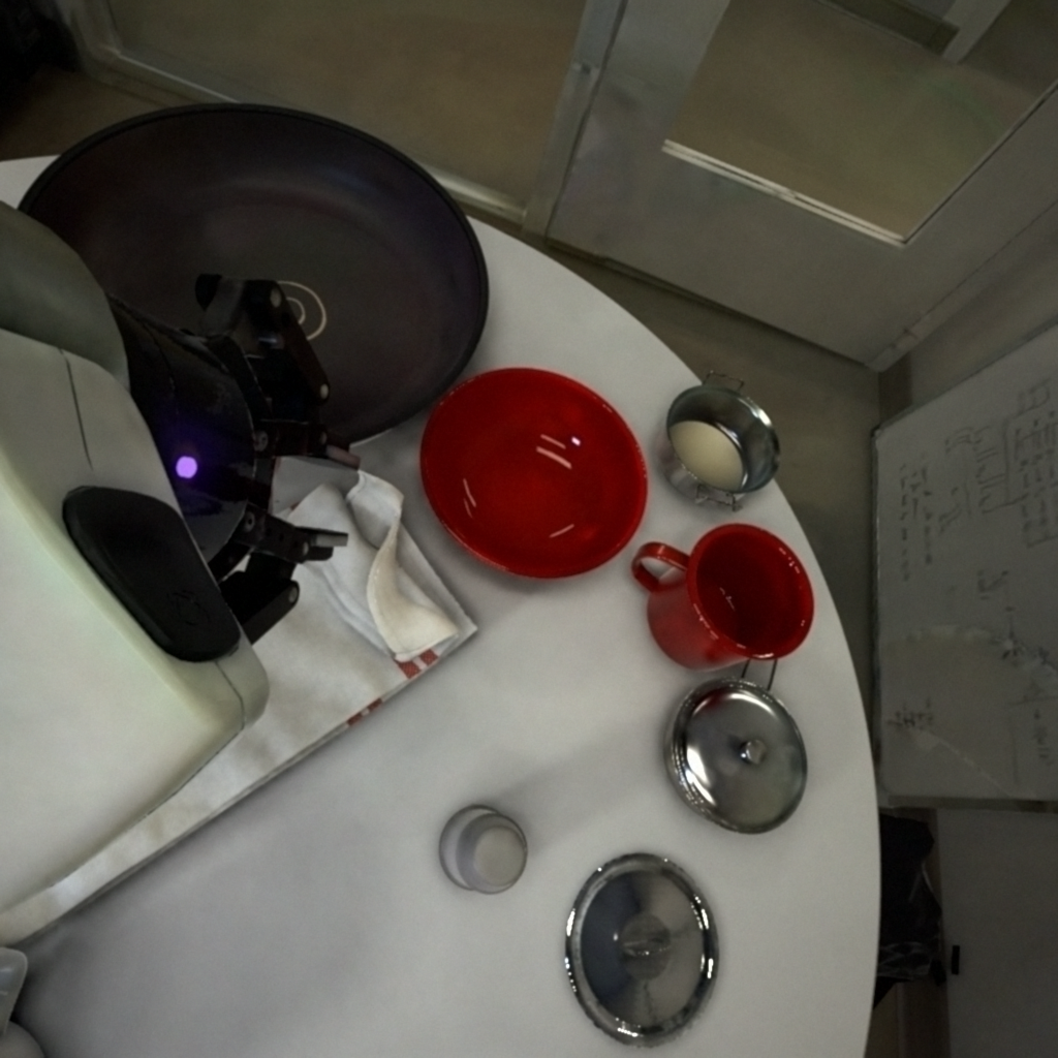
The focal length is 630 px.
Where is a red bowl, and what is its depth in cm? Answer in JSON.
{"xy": [494, 435], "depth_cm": 48.5}
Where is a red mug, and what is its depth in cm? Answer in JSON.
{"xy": [747, 567], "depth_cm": 45.8}
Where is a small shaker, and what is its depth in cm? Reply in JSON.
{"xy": [476, 835], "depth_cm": 32.8}
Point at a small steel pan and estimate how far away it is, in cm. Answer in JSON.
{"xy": [673, 720], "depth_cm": 43.1}
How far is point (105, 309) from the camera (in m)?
0.115
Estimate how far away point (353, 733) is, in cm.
39.4
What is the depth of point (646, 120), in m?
1.291
